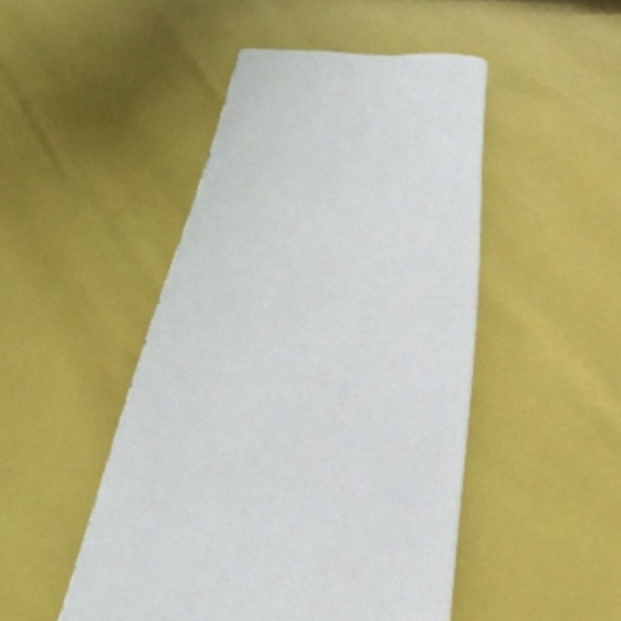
Of the surface at (x=94, y=559) and the surface at (x=385, y=256), the one with the larger depth is the surface at (x=385, y=256).
From the viewpoint of this photo, the surface at (x=211, y=559) is 17.4 cm away.
The camera's distance to the surface at (x=223, y=227) comes out to 22.4 cm.
Of the surface at (x=185, y=312) and the surface at (x=221, y=498), the shallower in depth is the surface at (x=221, y=498).
The camera is separated from the surface at (x=388, y=454) by 18.4 cm.
Measured point to point, the surface at (x=94, y=559) and the surface at (x=221, y=498) are 2.0 cm apart.
